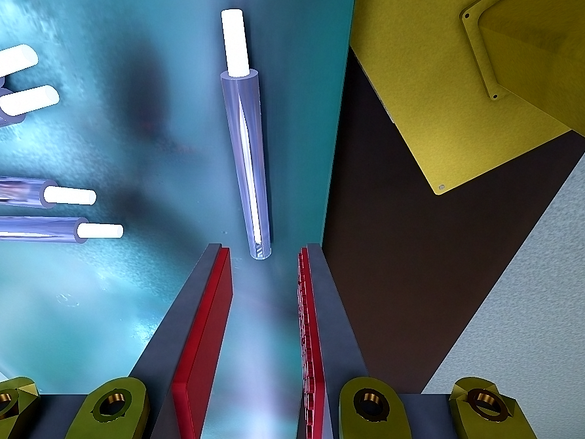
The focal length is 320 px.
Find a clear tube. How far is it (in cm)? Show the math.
Pixel: (253, 193)
Opposite edges: (228, 9), (269, 255)
Apparent span = sqrt((269 - 228)^2 + (255 - 9)^2) = 249 px
Actual span: about 13.0 cm
Distance = focal length * actual span / apparent span = 320 * 13.0 / 249 = 16.7 cm
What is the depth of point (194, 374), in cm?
7.0
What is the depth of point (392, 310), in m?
1.507
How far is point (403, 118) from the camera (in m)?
0.628
